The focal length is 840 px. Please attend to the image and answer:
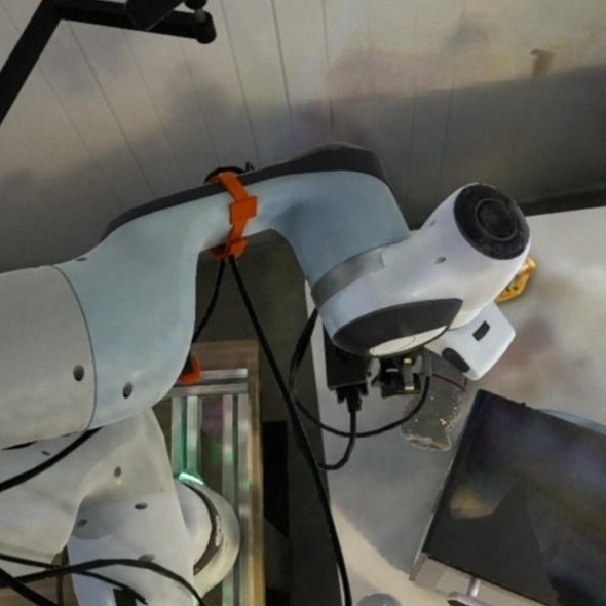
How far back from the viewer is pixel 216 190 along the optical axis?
628 millimetres

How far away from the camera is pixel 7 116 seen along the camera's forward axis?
1498 mm

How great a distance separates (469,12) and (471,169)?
0.56 meters

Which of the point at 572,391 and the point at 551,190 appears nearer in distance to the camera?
the point at 572,391

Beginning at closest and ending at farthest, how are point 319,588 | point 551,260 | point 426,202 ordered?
point 551,260
point 319,588
point 426,202

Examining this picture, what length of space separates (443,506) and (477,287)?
0.37 m

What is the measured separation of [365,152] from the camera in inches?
27.20

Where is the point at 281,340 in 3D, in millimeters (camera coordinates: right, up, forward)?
(-51, -91, 2037)

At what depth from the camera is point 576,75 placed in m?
1.66

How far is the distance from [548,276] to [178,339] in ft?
2.76

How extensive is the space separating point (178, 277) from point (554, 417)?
22.60 inches

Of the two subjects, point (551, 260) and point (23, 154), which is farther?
point (23, 154)

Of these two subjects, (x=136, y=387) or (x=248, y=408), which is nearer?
(x=136, y=387)

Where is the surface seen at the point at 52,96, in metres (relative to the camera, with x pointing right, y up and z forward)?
(-0.433, 0.359, 1.465)

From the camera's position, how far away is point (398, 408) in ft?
3.92

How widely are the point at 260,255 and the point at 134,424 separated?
1.33m

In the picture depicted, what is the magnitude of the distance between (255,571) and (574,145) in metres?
1.26

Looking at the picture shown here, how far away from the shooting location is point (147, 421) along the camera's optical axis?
838 mm

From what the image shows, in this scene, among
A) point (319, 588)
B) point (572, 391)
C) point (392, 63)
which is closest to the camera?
point (572, 391)

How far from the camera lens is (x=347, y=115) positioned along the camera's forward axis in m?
1.66

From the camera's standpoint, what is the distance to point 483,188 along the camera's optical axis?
661 millimetres

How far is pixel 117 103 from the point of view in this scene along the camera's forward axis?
4.958 ft

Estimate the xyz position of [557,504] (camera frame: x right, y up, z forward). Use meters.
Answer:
(0.286, -0.227, 0.930)
